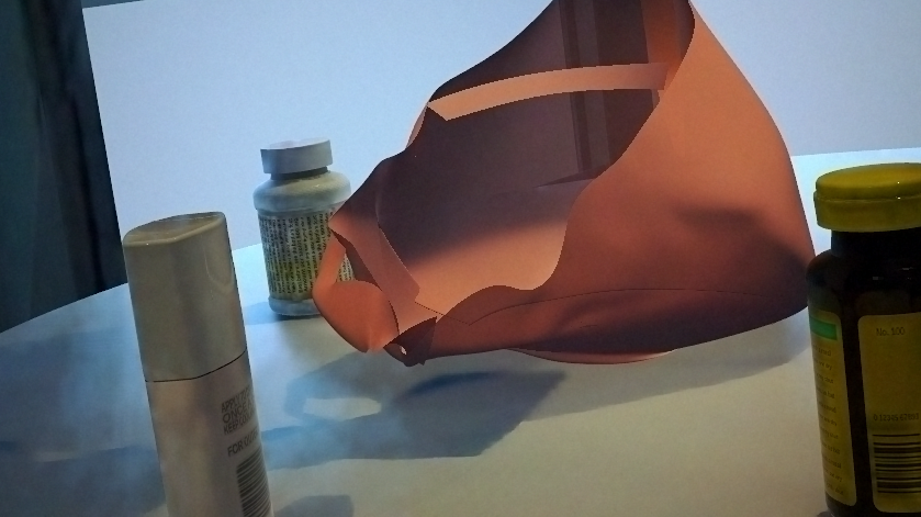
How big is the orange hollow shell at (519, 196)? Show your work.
Physical size ≈ 21.2 cm
Edge pixels: (324, 253), (775, 124)
Size in pixels = √((775 - 324)² + (253 - 124)²) = 469 px
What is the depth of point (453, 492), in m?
0.549
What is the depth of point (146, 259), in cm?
45.6
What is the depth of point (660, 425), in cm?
59.4
